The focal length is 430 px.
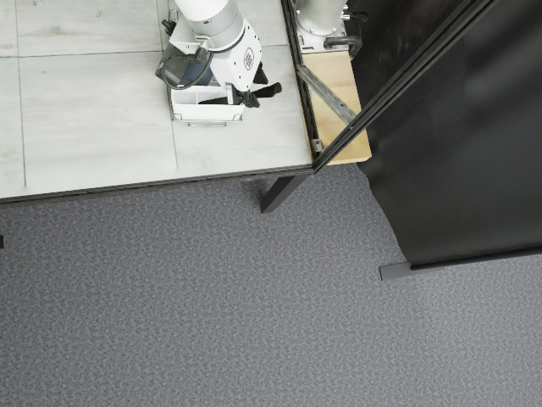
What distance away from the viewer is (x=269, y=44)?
1.08 metres

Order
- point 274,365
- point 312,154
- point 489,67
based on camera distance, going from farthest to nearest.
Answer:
point 274,365, point 489,67, point 312,154

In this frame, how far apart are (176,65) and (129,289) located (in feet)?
3.73

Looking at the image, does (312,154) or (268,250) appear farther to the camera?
(268,250)

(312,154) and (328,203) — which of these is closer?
(312,154)

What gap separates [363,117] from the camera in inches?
29.06

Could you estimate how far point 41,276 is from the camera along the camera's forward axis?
1596mm

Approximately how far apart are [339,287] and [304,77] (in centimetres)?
103.5

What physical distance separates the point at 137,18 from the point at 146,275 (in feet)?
3.19

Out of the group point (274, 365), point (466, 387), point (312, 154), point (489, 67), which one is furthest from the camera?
point (466, 387)

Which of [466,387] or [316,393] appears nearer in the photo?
[316,393]

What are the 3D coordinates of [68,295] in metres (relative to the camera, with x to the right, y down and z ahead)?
(-0.748, 0.339, 1.600)

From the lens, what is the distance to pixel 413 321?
6.018ft

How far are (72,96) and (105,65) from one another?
0.10 meters

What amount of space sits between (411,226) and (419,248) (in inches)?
3.70

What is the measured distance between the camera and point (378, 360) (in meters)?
1.77

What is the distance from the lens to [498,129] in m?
1.16

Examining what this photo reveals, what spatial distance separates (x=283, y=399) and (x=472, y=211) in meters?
0.98

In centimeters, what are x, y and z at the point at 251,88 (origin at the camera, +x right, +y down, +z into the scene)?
(-4.8, -27.5, 104.2)

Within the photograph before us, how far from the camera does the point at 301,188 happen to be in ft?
6.12

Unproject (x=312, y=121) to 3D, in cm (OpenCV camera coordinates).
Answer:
(9.8, -19.6, 104.0)

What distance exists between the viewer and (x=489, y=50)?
1.09 meters

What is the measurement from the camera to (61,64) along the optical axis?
3.169 feet
